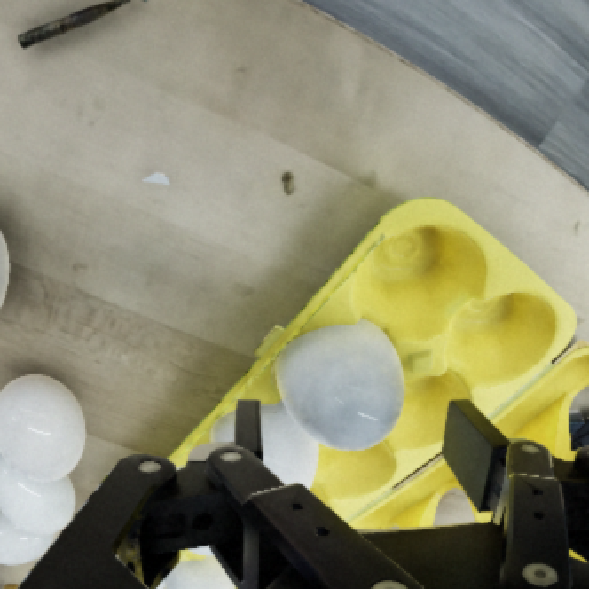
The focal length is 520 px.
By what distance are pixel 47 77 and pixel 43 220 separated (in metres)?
0.06

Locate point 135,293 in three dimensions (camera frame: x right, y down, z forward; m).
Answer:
(-0.064, 0.000, 0.202)

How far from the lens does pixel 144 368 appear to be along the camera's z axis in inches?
8.90

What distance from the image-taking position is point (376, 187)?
17.9 cm

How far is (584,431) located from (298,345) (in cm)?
19.7

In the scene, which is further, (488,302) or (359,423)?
(488,302)

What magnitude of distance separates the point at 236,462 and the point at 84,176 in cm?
11.7

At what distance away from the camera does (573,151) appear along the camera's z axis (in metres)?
1.14

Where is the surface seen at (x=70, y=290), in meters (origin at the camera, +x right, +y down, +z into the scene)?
(-0.093, -0.002, 0.199)

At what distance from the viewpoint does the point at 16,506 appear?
0.743ft

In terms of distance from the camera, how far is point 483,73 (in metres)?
1.02

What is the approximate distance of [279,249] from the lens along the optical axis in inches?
7.59

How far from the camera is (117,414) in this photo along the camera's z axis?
0.24 metres

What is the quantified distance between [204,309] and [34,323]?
0.08 metres

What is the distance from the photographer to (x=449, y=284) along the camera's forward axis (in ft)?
0.61

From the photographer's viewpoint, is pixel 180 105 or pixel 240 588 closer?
pixel 240 588

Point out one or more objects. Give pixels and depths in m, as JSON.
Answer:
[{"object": "white egg", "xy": [350, 364], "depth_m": 0.161}]

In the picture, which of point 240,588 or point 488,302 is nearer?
point 240,588
